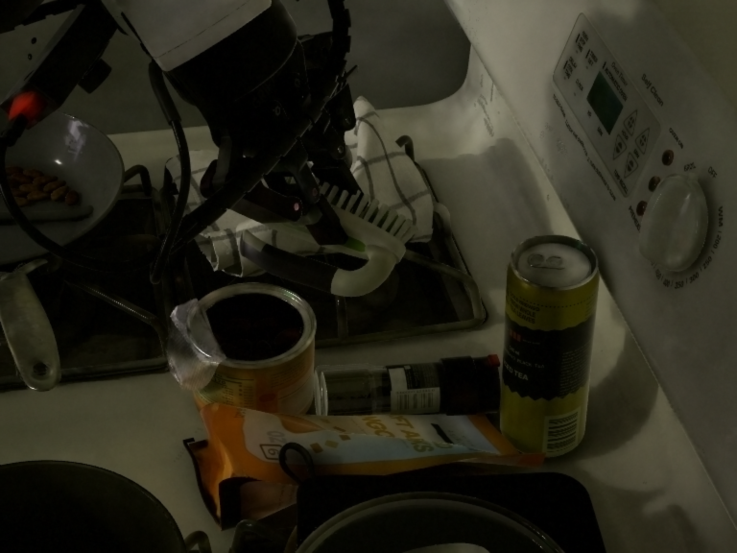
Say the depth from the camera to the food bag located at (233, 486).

Close to 87.9 cm.

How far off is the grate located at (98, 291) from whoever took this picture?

Close to 105.6 cm.

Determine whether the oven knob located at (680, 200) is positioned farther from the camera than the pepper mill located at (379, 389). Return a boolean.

false

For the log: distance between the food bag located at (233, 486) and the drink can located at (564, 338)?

It comes to 22.1 cm.

